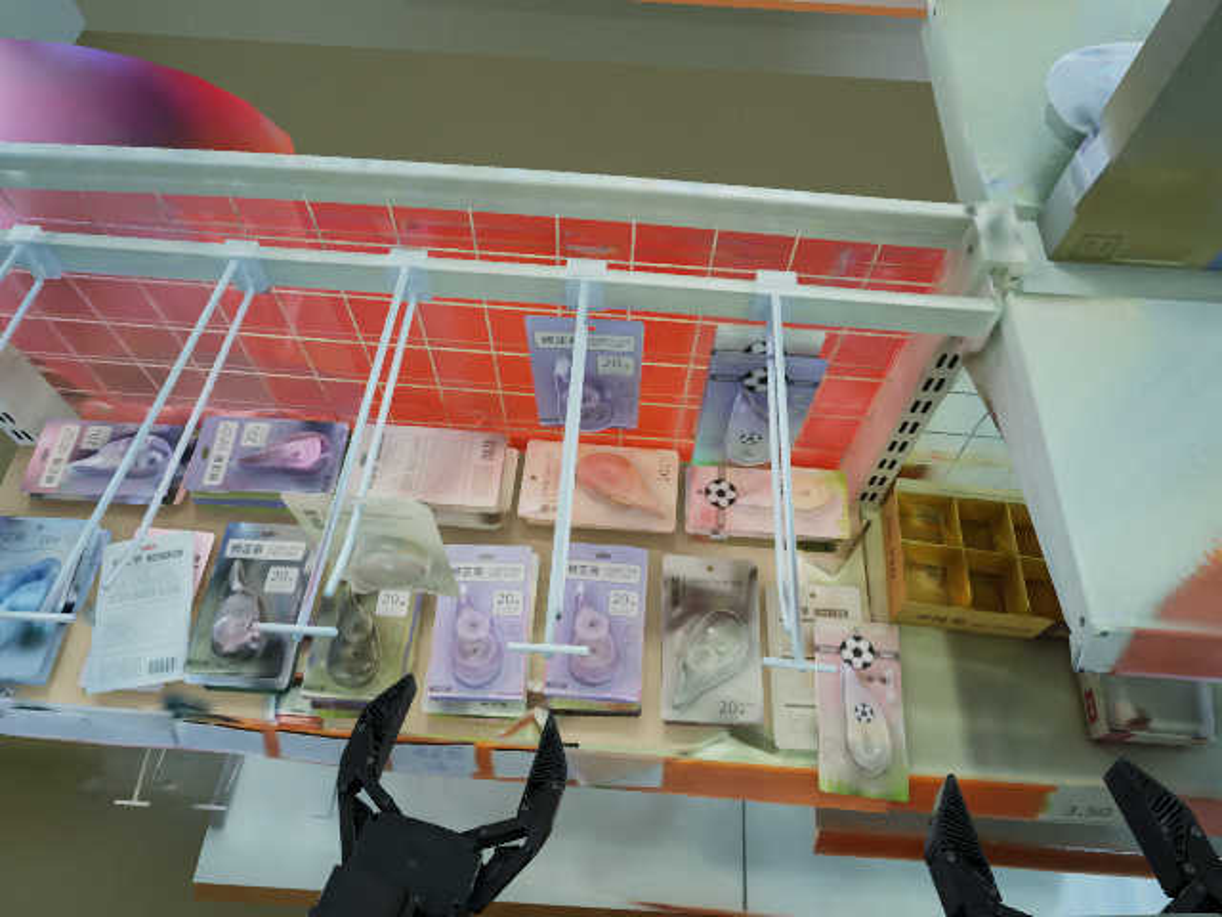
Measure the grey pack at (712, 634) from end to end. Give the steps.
Real span ~ 15.8 cm
Edge pixels: (712, 558), (712, 722)
Apparent span = 722 - 558 = 164 px
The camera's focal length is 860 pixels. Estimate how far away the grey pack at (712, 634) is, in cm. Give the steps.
Distance from the camera = focal length * real span / apparent span = 860 * 15.8 / 164 = 82.9 cm
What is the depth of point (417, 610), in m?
0.817
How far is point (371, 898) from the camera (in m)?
0.443
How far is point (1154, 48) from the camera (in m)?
0.522
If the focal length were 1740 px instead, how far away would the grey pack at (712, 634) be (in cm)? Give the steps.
Distance from the camera = focal length * real span / apparent span = 1740 * 15.8 / 164 = 167.6 cm
